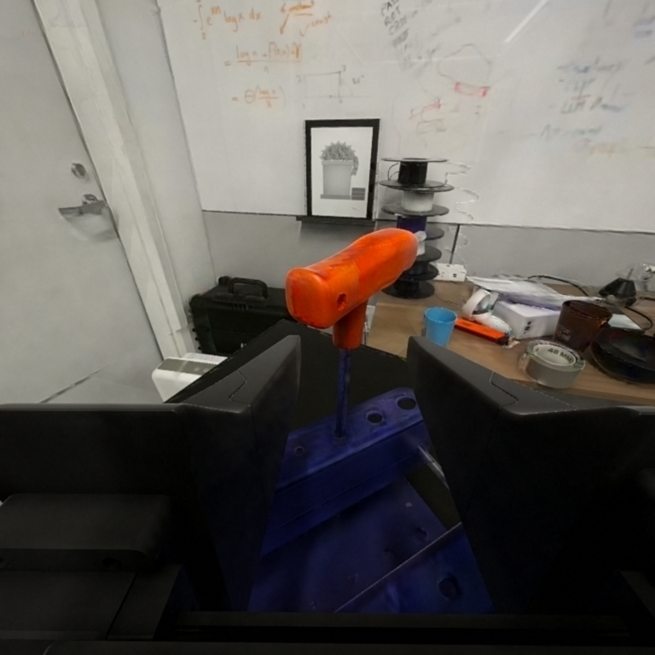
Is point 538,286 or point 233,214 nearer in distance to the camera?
point 538,286

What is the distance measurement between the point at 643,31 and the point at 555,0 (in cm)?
24.0

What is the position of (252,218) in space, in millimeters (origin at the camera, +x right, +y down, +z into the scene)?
(-327, -477, 1313)

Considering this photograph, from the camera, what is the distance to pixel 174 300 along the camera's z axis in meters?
1.244

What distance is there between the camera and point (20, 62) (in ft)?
2.564

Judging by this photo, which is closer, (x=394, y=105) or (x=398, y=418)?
(x=398, y=418)

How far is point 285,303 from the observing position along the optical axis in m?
1.303

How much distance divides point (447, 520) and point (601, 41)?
1275 millimetres

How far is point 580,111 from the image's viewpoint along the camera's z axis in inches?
34.97

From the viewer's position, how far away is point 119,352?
1.181 metres

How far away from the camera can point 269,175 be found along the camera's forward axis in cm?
120.0

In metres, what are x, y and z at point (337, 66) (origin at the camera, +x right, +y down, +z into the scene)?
(0.032, -0.847, 0.974)

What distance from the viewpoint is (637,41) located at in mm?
794

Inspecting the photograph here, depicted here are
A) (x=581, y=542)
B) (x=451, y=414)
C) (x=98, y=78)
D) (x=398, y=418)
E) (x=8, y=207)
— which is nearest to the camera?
(x=581, y=542)

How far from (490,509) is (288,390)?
5.6 centimetres

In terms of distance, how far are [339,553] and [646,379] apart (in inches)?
31.15

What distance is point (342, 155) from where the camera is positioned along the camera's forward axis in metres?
1.082
